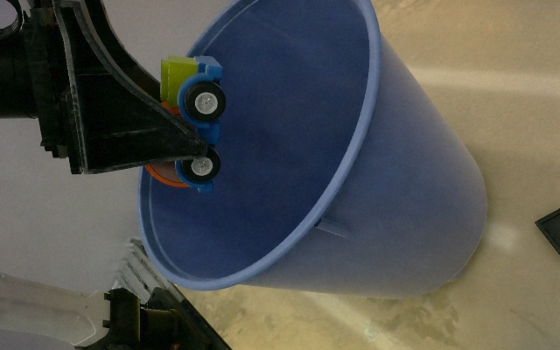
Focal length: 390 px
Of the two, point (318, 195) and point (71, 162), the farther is point (318, 195).
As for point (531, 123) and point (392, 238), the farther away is point (531, 123).
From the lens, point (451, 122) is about 468 mm away.
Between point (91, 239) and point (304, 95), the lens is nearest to point (304, 95).
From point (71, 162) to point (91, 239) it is 677 mm.
